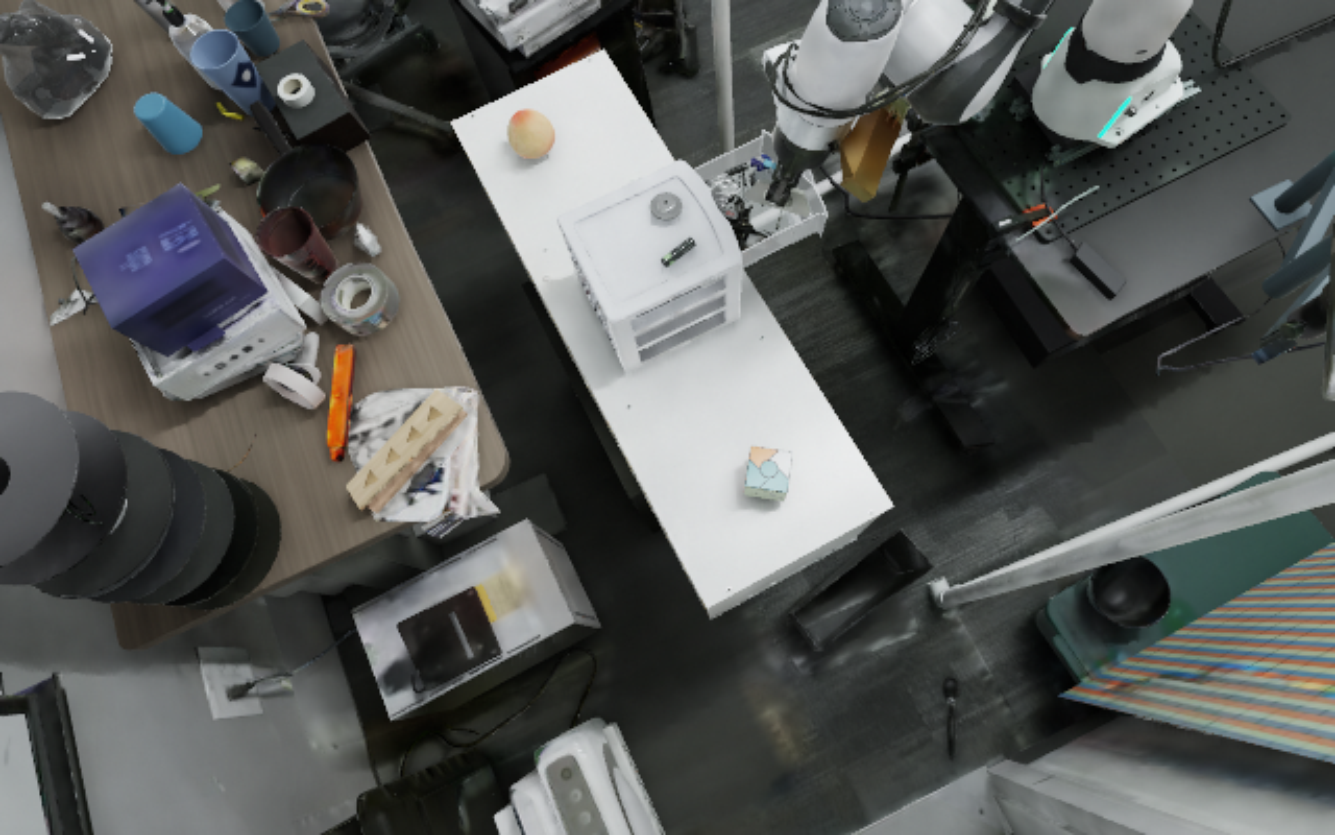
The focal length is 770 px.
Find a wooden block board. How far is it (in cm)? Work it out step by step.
Position in the image: (395, 464)
Opposite edges: (357, 505), (452, 401)
Size in the image = √((452 - 357)² + (505 - 401)²) = 141 px
Physical size ≈ 20.8 cm
Depth = focal length × physical size / size in the image = 770 × 20.8 / 141 = 113.6 cm
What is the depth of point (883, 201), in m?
2.093
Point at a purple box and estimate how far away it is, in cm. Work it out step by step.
Position in the image: (182, 272)
Opposite edges: (106, 317), (235, 238)
Size in the image = √((235 - 106)² + (317 - 238)²) = 151 px
Physical size ≈ 20.7 cm
Depth = focal length × physical size / size in the image = 770 × 20.7 / 151 = 105.6 cm
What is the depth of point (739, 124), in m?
2.201
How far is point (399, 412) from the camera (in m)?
1.231
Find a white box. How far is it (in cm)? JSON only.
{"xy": [243, 337], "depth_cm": 114.5}
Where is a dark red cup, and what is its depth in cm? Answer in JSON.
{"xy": [295, 236], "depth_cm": 126.4}
